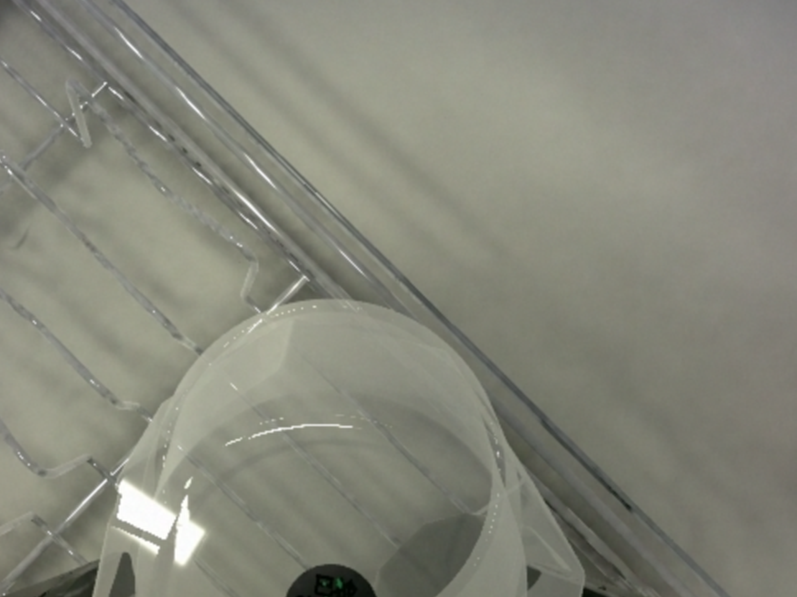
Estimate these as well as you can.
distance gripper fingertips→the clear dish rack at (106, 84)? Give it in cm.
That's about 22.8 centimetres.
